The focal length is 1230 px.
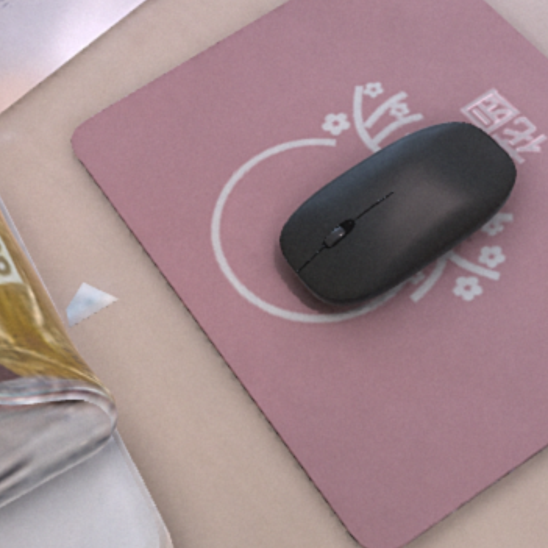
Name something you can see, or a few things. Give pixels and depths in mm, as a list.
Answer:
- black wireless mouse [420,174]: 539 mm

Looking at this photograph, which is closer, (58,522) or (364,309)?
(58,522)

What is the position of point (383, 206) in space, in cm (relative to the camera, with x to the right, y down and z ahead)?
(4.7, -2.9, 53.3)

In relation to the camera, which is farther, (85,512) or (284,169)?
(284,169)

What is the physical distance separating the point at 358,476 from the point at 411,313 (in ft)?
0.256

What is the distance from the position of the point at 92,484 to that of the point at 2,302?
0.266ft

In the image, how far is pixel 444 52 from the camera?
0.605 meters

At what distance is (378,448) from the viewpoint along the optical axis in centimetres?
50.5

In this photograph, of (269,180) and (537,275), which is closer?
(537,275)

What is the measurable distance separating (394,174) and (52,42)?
0.698 feet

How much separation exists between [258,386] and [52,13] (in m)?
0.254

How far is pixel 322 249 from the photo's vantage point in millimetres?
535

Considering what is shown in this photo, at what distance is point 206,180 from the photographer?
0.584 m

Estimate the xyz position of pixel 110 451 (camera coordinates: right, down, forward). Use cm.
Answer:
(-6.6, 7.2, 49.3)

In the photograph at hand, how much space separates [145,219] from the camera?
57.7 cm

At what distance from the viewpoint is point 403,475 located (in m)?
0.498

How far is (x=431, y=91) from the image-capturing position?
593 millimetres

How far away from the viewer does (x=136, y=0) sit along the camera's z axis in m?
0.650
